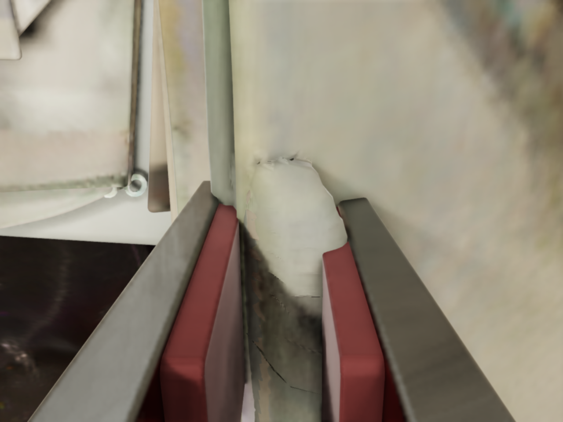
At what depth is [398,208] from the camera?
0.221 feet

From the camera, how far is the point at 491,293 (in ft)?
0.26

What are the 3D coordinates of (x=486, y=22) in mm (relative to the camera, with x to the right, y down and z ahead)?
(26, -24, 64)

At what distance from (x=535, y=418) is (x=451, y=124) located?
0.201ft

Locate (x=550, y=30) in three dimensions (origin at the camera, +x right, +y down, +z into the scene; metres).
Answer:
(0.037, -0.024, 0.068)

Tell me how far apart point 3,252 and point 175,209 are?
0.40m

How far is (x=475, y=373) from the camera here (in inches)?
1.25

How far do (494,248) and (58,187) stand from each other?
0.772 ft

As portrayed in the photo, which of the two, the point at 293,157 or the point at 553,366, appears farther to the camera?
the point at 553,366

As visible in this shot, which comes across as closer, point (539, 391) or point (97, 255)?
point (539, 391)

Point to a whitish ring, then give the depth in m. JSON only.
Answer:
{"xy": [143, 185], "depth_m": 0.283}

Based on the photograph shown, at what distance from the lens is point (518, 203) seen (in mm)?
75

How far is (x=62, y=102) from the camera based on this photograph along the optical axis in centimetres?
24.3

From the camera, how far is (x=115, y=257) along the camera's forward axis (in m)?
0.49

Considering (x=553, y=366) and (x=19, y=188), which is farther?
(x=19, y=188)

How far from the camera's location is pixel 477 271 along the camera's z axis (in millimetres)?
76

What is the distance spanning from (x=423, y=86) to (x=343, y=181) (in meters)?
0.02

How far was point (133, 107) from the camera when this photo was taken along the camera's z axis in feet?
0.85
